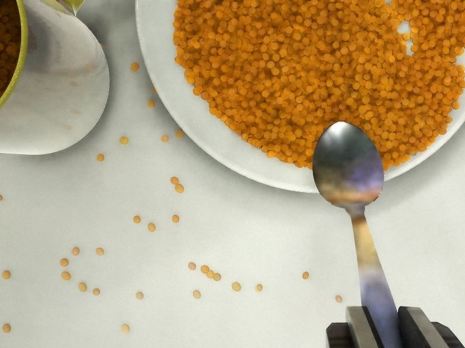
What left-right shift would put the TCP in line with the plate seen at (x=237, y=150), in cm?
Answer: left: 5.4 cm
From the hand camera, give the plate seen at (x=237, y=150)'s vertical offset from the gripper centerline. Measure in cm.
Answer: up: 4.9 cm
